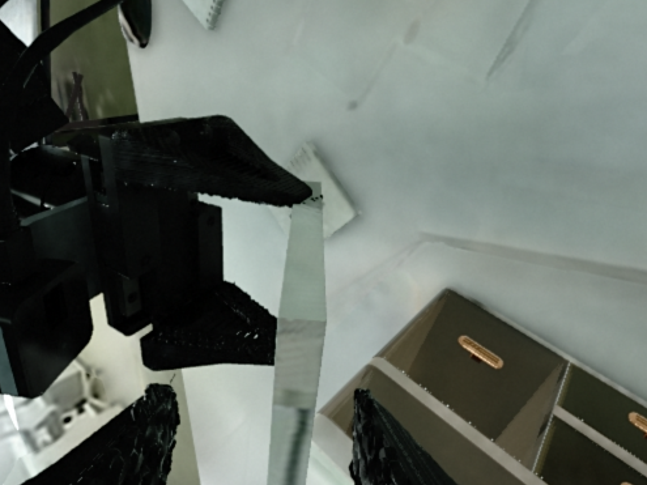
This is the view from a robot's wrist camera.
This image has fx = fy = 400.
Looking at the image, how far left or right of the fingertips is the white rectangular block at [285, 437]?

5 mm right, approximately.

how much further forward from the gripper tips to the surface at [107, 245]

101 mm in the pointing direction.

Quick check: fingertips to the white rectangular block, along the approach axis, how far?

Still 9 mm.

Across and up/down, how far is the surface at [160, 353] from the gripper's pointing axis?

Move the gripper 59 mm left and 56 mm down.

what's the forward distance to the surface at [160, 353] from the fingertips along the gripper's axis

About 91 mm.

